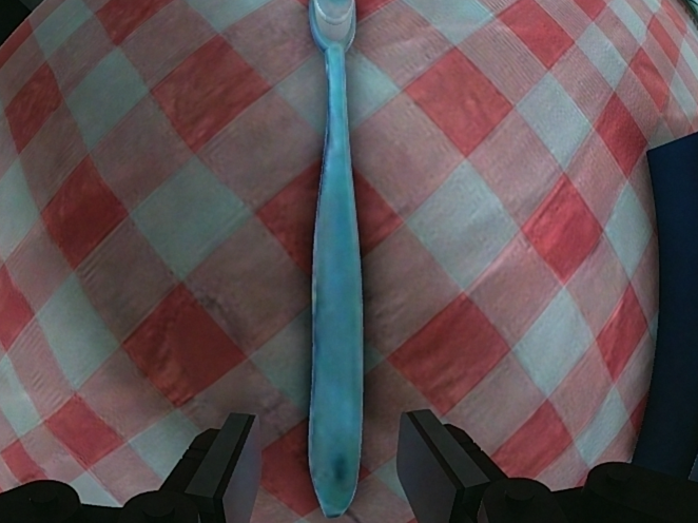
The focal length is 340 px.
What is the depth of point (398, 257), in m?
0.096
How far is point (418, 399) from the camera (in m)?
0.091
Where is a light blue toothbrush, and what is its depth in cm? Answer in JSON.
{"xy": [327, 475], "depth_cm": 8.2}
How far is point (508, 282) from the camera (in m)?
0.095
